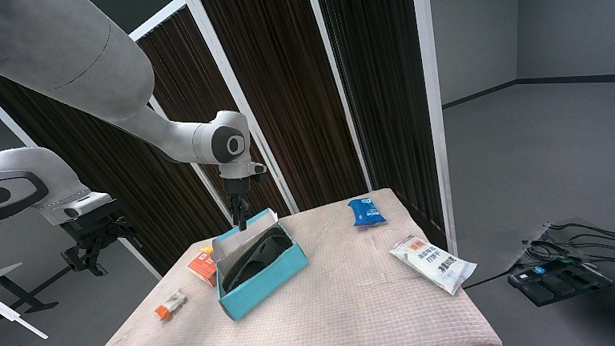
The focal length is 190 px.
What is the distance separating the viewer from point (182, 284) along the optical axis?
82.2cm

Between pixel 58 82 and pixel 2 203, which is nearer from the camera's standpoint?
pixel 58 82

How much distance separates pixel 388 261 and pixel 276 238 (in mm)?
399

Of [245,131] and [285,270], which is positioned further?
[285,270]

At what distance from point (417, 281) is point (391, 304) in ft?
0.29

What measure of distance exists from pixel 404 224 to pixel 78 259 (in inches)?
35.49

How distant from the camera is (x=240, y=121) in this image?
494 millimetres

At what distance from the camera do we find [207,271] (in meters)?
0.76

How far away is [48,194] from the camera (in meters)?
0.41

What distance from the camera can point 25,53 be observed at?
0.517 ft

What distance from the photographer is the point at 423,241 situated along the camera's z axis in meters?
0.55

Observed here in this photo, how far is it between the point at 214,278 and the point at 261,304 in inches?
10.05

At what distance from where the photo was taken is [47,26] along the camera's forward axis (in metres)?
0.16

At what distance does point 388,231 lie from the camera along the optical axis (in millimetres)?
654

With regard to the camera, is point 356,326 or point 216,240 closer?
point 356,326

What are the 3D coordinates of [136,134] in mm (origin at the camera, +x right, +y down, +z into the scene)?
(-323, -72, 356)

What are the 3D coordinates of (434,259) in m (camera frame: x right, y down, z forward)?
(0.320, 0.217, 0.476)

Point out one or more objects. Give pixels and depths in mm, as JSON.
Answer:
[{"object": "shoebox", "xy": [234, 300], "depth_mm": 552}, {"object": "white snack bag", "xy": [438, 263], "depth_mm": 465}, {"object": "blue snack bag", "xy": [362, 211], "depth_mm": 739}]
